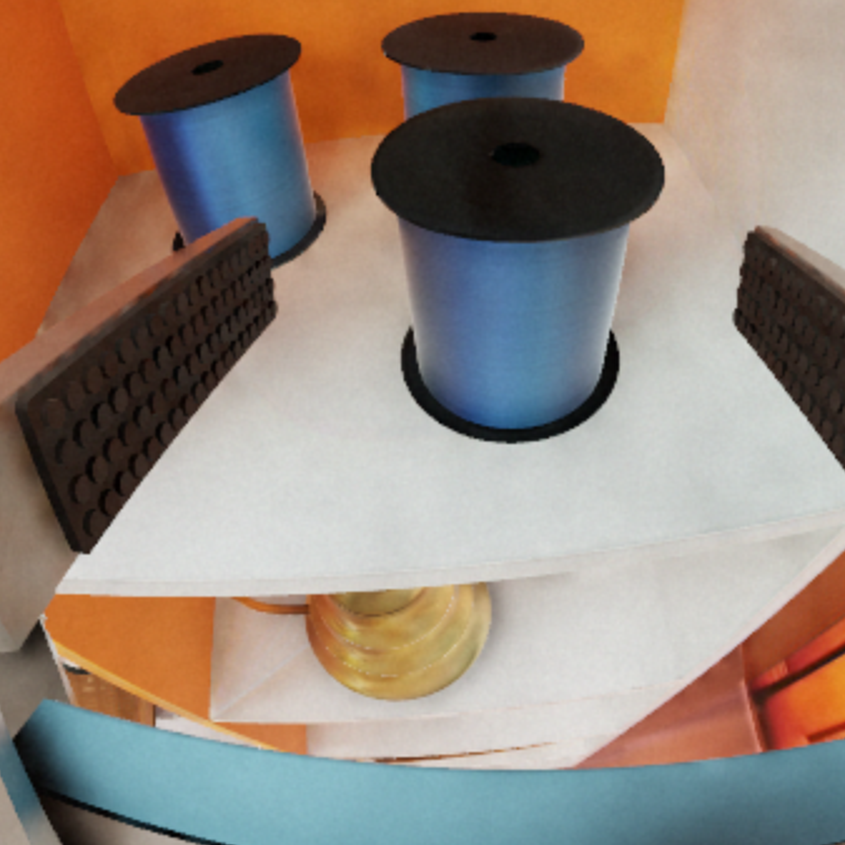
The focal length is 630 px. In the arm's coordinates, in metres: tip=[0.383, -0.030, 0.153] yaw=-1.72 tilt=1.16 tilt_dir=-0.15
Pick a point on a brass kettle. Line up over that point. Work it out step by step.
Brass kettle: pixel (372, 650)
Spot straight below the gripper: (501, 500)
Gap right in the image ≈ -0.086 m
Gap up in the image ≈ -0.001 m
Image right, in the arm's axes = (cos(yaw), sin(yaw)) = (cos(-1.72), sin(-1.72)) = (-0.149, -0.989)
Image up, in the arm's axes = (-sin(yaw), cos(yaw)) = (0.989, -0.149)
Move = gap right × image right + gap up × image up = -0.086 × (-0.149, -0.989) + (-0.001) × (0.989, -0.149) = (0.012, 0.085) m
New position = tip + move = (0.383, -0.030) + (0.012, 0.085) = (0.395, 0.055) m
Distance to move = √(0.012² + 0.085²) = 0.086 m
Already lined up (within 0.02 m)? 0.086 ≥ 0.02, so no
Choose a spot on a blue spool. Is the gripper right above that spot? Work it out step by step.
Blue spool: pixel (530, 226)
Spot straight below the gripper: (501, 500)
Gap right in the image ≈ 0.007 m
Gap up in the image ≈ 0.027 m
Image right, in the arm's axes = (cos(yaw), sin(yaw)) = (cos(-1.72), sin(-1.72)) = (-0.149, -0.989)
Image up, in the arm's axes = (-sin(yaw), cos(yaw)) = (0.989, -0.149)
Move = gap right × image right + gap up × image up = 0.007 × (-0.149, -0.989) + 0.027 × (0.989, -0.149) = (0.026, -0.011) m
New position = tip + move = (0.383, -0.030) + (0.026, -0.011) = (0.409, -0.041) m
Distance to move = √(0.026² + (-0.011)²) = 0.028 m
Lined up (within 0.02 m)? 0.028 ≥ 0.02, so no
